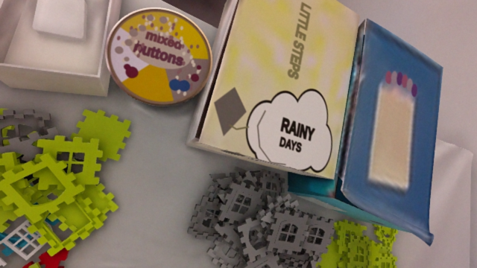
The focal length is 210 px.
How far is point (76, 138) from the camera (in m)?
0.21
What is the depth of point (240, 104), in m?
0.21
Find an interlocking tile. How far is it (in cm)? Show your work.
Pixel: (324, 249)
Edges: (312, 250), (323, 217)
Span in the image = √((323 - 312)² + (250 - 217)²) = 35 px
Physical span ≈ 4.9 cm
Distance = focal length · physical span / span in the image = 210 · 4.9 / 35 = 29.4 cm
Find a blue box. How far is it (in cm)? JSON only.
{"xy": [376, 173], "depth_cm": 26.1}
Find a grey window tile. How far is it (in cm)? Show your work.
Pixel: (294, 246)
Edges: (280, 253), (293, 211)
Span in the image = √((293 - 280)² + (253 - 211)²) = 44 px
Physical span ≈ 5.3 cm
Distance = focal length · physical span / span in the image = 210 · 5.3 / 44 = 25.3 cm
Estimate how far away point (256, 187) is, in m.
0.29
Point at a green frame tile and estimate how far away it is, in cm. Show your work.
Pixel: (13, 196)
Edges: (26, 163), (53, 212)
Span in the image = √((53 - 26)² + (212 - 163)²) = 56 px
Physical span ≈ 5.3 cm
Distance = focal length · physical span / span in the image = 210 · 5.3 / 56 = 19.9 cm
